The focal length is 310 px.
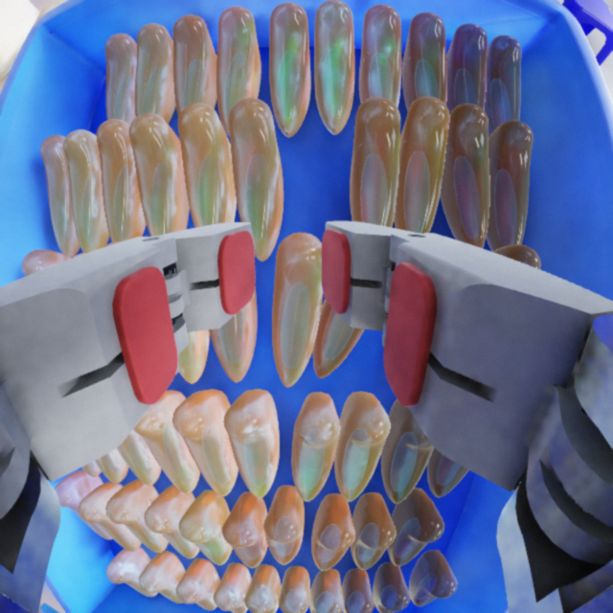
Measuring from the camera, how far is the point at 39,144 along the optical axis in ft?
0.51

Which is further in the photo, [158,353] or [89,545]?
[89,545]

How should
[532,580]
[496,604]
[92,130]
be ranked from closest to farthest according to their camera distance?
[532,580] → [496,604] → [92,130]

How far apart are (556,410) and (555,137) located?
20.4 centimetres

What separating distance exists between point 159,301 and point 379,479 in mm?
210

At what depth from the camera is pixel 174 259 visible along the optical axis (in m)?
0.09

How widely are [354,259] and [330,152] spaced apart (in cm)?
12.5

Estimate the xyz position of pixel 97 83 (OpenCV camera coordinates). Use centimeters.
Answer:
(-19.3, -20.6, 19.2)

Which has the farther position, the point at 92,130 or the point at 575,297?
the point at 92,130

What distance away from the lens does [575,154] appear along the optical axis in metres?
0.12

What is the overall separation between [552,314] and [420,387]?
32 mm

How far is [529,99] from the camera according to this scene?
0.15 metres

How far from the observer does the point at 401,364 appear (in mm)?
67

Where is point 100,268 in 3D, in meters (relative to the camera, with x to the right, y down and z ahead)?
(-0.041, -0.008, 0.053)

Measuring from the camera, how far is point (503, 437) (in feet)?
0.15

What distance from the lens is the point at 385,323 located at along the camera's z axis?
0.10 m

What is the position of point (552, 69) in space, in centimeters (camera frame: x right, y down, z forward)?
(16.4, -15.8, 12.0)

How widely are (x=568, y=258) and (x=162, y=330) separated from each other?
20.6 centimetres

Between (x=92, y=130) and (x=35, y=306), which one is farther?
(x=92, y=130)

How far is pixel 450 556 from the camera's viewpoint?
8.00 inches

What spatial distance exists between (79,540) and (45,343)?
32.8cm

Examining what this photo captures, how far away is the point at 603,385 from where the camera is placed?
2.2 cm

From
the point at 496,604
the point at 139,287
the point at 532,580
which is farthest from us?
the point at 496,604
